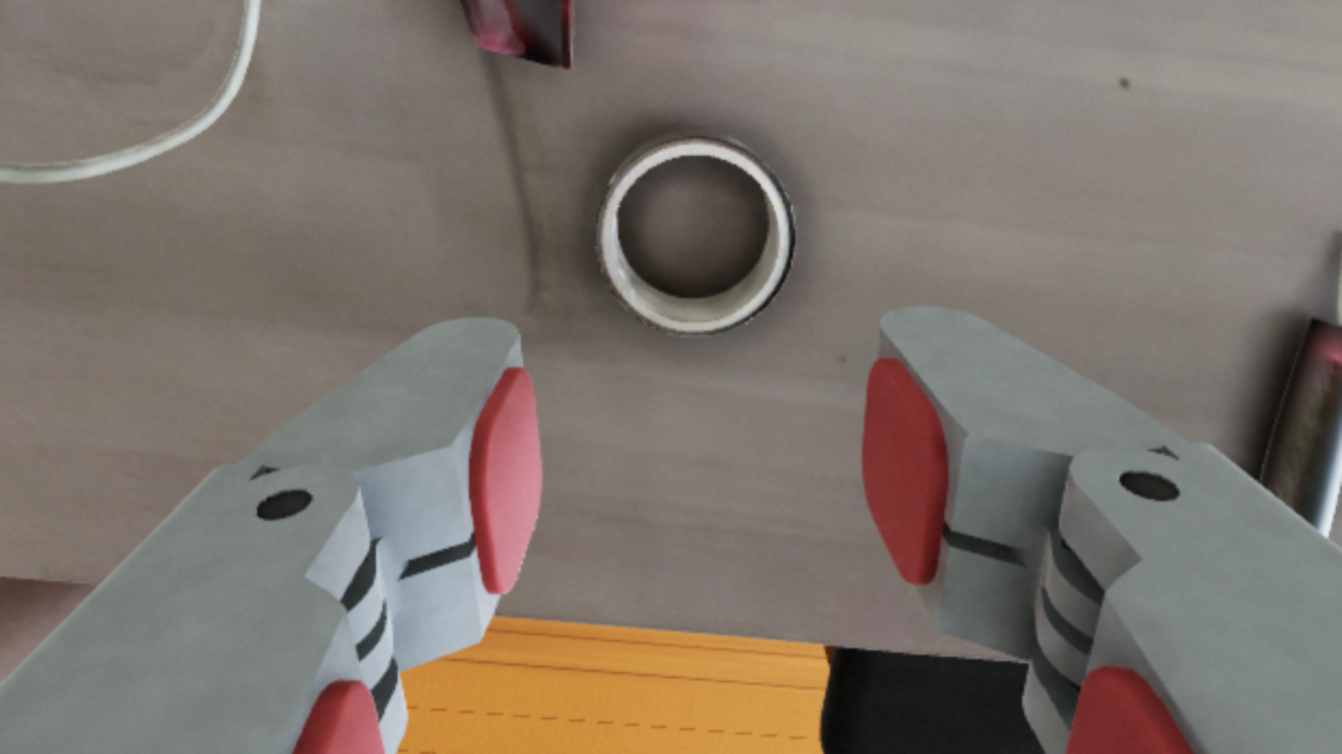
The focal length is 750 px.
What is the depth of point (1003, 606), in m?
0.10
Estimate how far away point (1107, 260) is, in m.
0.20
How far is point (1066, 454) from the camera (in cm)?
9.4
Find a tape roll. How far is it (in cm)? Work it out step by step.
Position in the image: (638, 303)
Edge pixels: (622, 163), (765, 306)
Span in pixels = √((765 − 622)² + (306 − 163)²) = 202 px
True span ≈ 4.7 cm
Distance from the camera = focal length × true span ÷ span in pixels = 750 × 4.7 ÷ 202 = 17.5 cm
